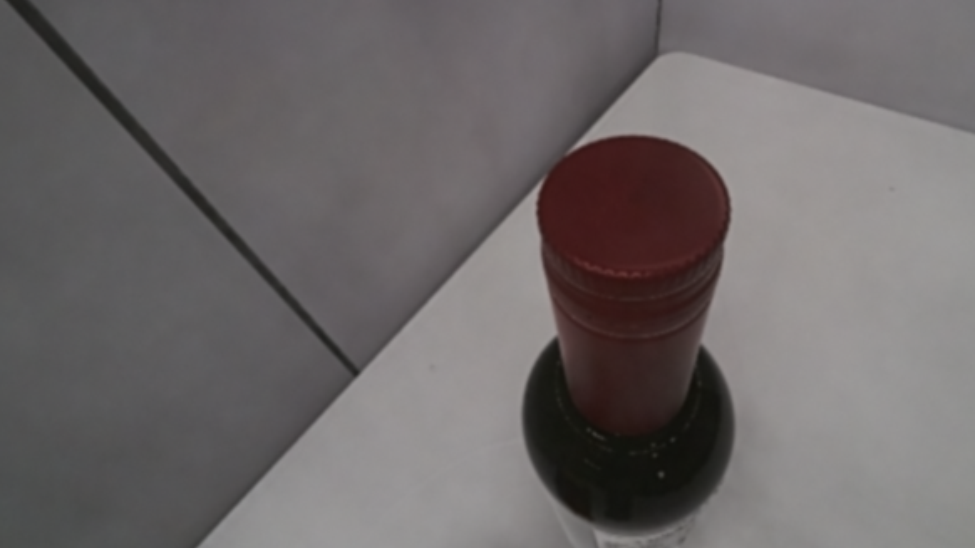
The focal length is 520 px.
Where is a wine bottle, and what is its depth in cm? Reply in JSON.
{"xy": [603, 473], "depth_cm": 12.3}
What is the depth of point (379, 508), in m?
0.27
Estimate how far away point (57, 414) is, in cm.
18.8
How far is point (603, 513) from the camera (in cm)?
12.7
